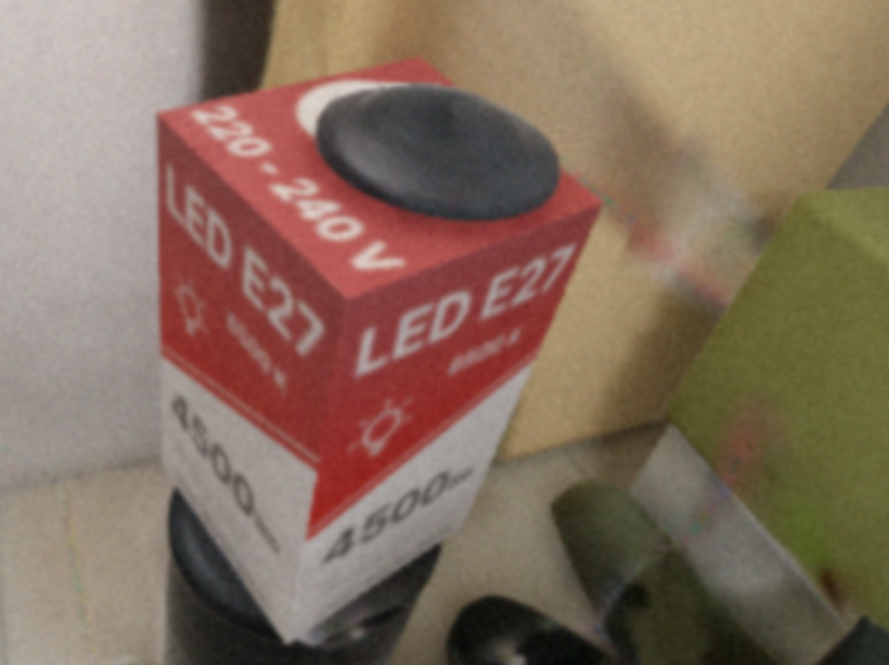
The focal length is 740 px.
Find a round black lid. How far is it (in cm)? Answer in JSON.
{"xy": [456, 153], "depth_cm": 29.0}
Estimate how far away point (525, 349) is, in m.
0.367
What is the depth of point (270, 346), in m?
0.298
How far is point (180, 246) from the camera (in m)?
0.335
